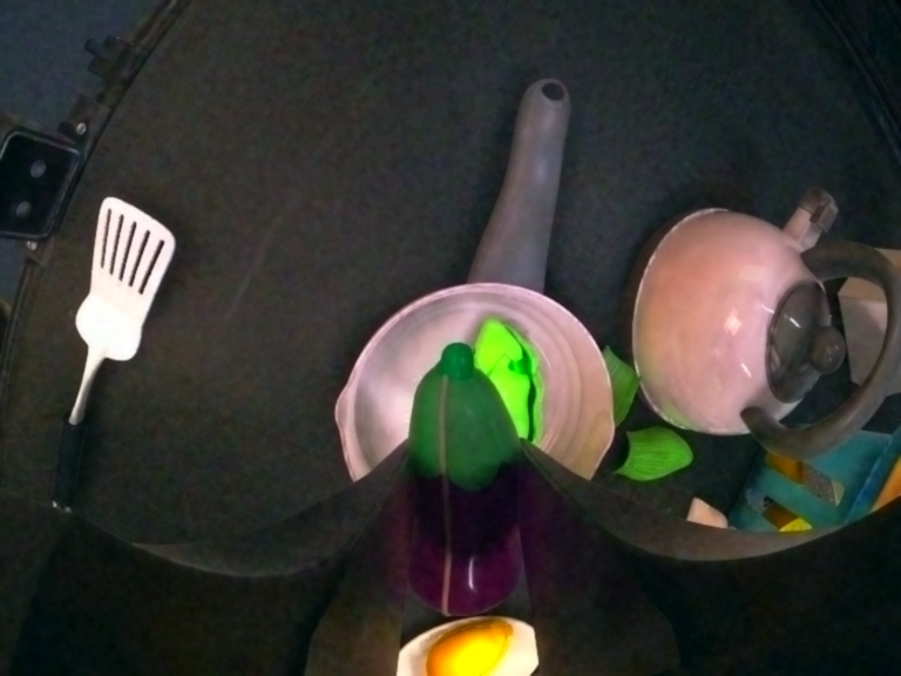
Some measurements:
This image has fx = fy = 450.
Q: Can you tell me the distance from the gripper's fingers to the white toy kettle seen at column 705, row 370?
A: 11.8 cm.
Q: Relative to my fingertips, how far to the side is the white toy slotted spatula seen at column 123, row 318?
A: Left by 15.2 cm.
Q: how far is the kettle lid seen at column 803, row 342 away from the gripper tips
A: 15.4 cm.
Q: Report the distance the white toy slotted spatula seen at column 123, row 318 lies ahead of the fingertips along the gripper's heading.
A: 5.7 cm.
